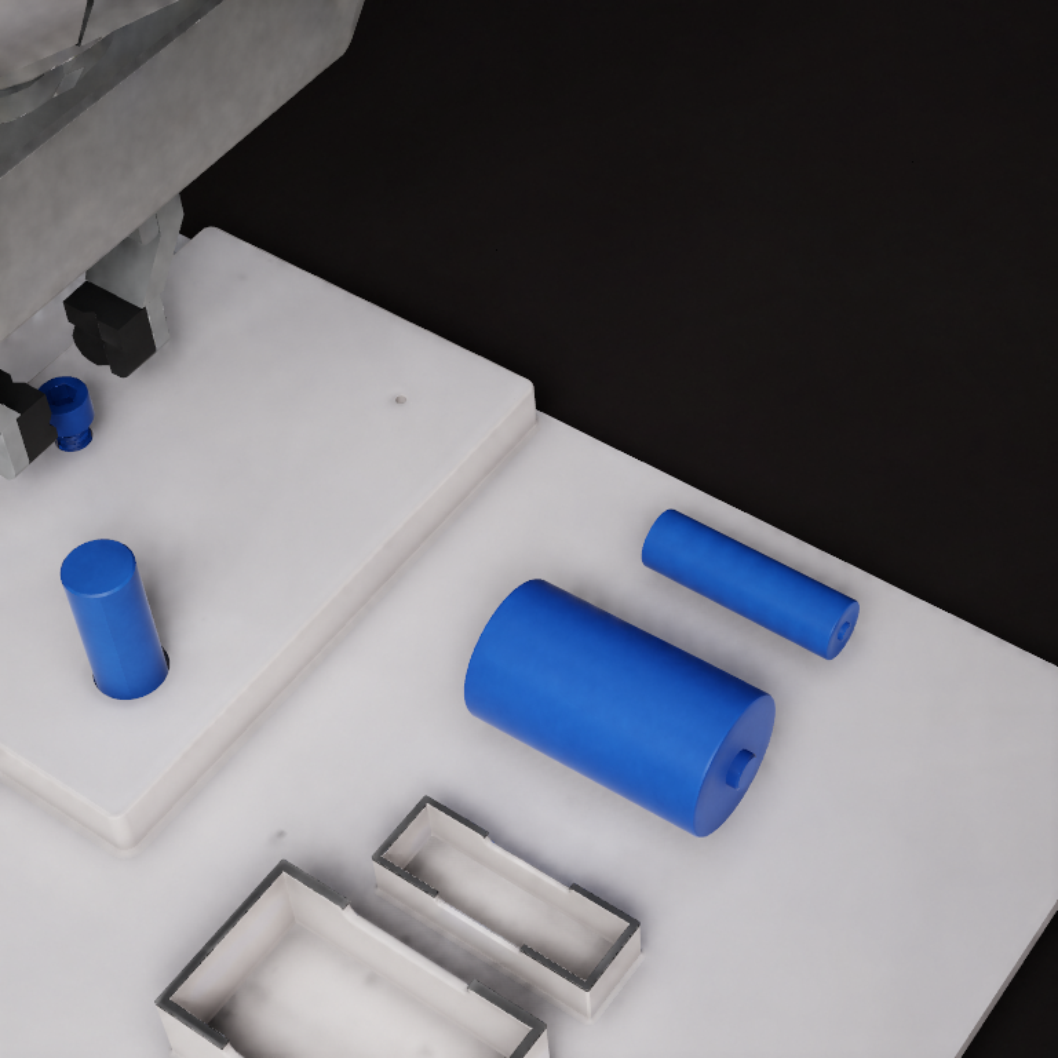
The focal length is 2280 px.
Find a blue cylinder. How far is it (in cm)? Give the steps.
Pixel: (139, 670)
Endpoints: (78, 631), (150, 607)
Span in pixels = √((150 - 78)² + (631 - 607)²) = 76 px
True span ≈ 1.6 cm
Distance from the camera = focal length × true span / span in pixels = 2280 × 1.6 / 76 = 48.0 cm
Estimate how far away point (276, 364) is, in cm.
55.8
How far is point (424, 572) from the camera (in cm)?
53.1
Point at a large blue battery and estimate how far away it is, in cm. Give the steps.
Pixel: (638, 686)
Endpoints: (480, 635), (754, 776)
Span in pixels = √((754 - 480)² + (776 - 635)²) = 308 px
True span ≈ 6.4 cm
Distance from the camera = focal length × true span / span in pixels = 2280 × 6.4 / 308 = 47.4 cm
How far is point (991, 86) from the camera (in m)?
0.641
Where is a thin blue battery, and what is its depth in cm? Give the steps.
Pixel: (712, 559)
Endpoints: (647, 533), (851, 635)
Span in pixels = √((851 - 647)² + (635 - 533)²) = 228 px
True span ≈ 5.2 cm
Distance from the camera = focal length × true span / span in pixels = 2280 × 5.2 / 228 = 52.0 cm
